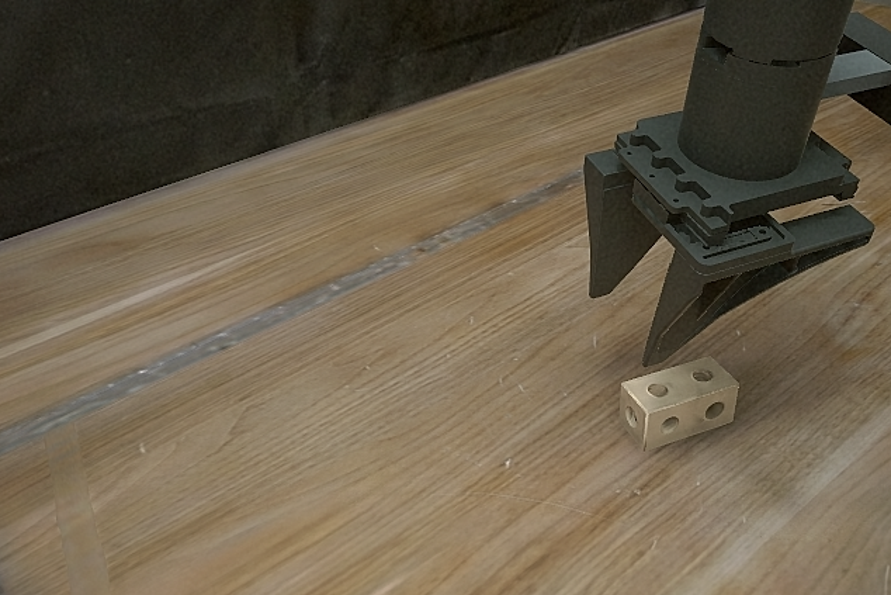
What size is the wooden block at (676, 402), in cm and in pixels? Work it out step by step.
Real size ≈ 7.1 cm
Endpoints: (620, 421), (737, 382)
Apparent size = sqrt((737 - 620)^2 + (421 - 382)^2) = 123 px
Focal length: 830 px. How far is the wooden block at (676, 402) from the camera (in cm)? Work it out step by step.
Distance from the camera = focal length * real size / apparent size = 830 * 7.1 / 123 = 47.9 cm
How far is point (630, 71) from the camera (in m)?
1.00
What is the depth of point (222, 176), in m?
0.80
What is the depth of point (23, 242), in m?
0.70
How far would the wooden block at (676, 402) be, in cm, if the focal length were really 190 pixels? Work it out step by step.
Distance from the camera = focal length * real size / apparent size = 190 * 7.1 / 123 = 11.0 cm
